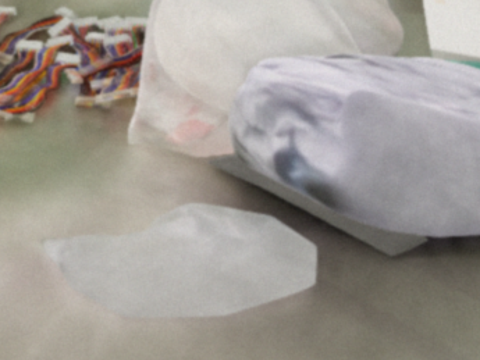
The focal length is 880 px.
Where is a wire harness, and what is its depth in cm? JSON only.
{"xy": [13, 70], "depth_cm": 70.9}
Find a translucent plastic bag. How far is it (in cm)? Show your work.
Pixel: (221, 278)
Edges: (77, 290), (303, 236)
Size in the image = sqrt((303 - 77)^2 + (290 - 236)^2) = 232 px
Real size: about 14.4 cm
Depth = focal length * real size / size in the image = 880 * 14.4 / 232 = 54.6 cm
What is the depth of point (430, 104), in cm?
57.6
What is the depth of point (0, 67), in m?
0.718
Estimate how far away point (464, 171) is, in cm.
54.7
